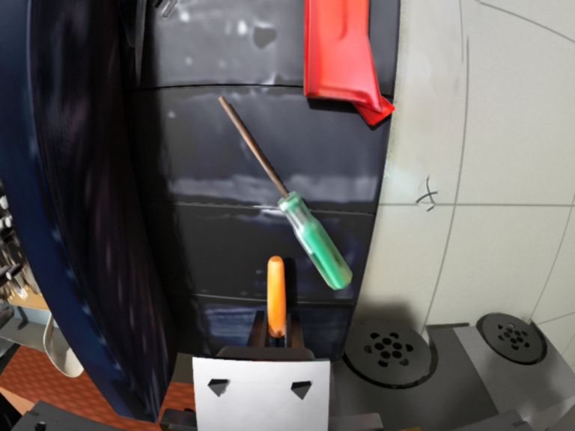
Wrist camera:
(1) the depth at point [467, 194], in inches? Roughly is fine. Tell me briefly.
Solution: Looks like 20 inches.
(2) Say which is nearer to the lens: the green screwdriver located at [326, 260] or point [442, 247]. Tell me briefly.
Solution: Looks like the green screwdriver located at [326, 260].
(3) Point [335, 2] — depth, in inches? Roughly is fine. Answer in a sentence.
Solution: It's roughly 4 inches from the lens.
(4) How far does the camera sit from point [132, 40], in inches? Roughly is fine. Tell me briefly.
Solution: Looks like 4 inches.
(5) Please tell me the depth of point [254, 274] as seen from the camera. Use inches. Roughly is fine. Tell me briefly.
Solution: Maybe 6 inches.
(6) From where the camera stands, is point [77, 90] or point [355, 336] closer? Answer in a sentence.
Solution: Point [77, 90] is nearer the lens.
